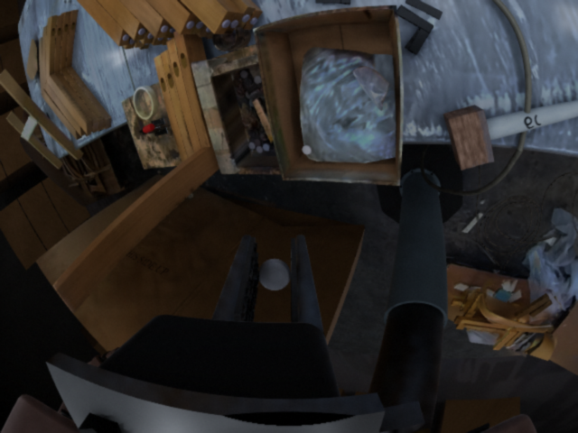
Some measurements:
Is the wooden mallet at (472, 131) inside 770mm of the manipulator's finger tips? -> Yes
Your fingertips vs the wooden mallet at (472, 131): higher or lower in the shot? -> Lower
